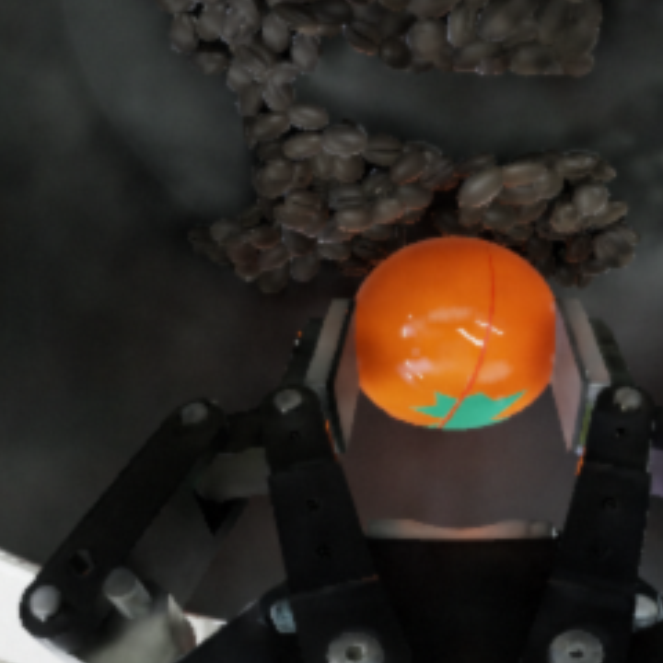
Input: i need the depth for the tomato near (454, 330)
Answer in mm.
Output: 124
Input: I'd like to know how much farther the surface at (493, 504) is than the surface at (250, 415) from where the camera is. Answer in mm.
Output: 42
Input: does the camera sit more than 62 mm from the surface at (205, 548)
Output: yes
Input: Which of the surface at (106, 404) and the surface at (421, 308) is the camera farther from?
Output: surface at (106, 404)
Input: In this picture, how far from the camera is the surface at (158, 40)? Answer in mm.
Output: 116
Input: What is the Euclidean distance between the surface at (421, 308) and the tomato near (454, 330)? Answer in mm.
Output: 9
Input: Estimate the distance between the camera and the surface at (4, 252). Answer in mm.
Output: 129
